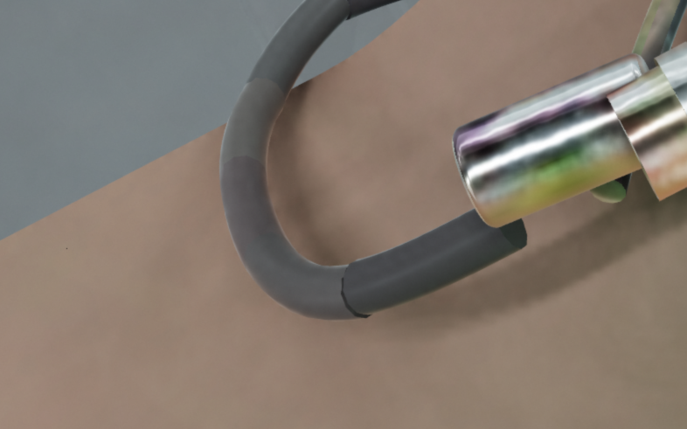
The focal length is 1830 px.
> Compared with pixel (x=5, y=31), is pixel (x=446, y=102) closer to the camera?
Yes.
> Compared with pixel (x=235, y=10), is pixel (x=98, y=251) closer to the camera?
Yes.
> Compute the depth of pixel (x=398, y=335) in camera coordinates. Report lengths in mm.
414
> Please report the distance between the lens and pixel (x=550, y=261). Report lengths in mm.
402
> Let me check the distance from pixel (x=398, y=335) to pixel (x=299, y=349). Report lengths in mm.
25
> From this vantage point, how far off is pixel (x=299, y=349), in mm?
423
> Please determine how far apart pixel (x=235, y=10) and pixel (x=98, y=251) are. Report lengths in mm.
645
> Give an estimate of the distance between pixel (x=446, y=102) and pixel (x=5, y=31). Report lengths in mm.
659
